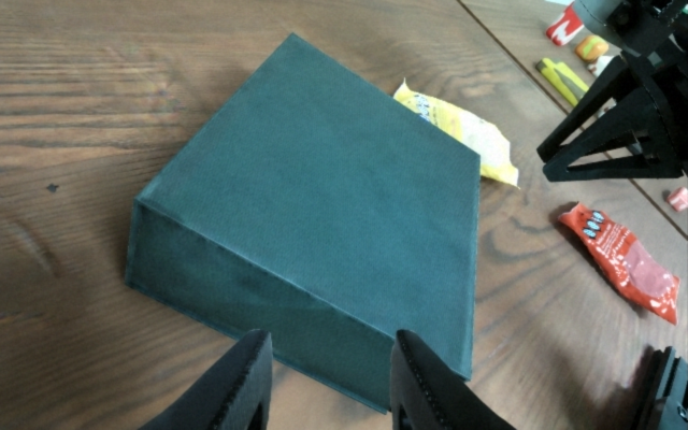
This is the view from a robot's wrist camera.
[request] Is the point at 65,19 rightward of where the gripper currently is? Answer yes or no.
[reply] no
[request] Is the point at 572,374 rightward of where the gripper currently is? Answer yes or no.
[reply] yes
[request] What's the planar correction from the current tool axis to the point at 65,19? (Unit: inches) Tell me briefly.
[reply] The gripper should go 8.5 inches left and 2.6 inches up.
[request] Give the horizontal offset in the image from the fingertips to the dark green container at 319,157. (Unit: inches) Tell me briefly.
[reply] 0.4 inches left or so.
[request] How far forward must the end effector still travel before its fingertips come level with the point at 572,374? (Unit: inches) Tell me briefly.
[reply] 7.9 inches more.
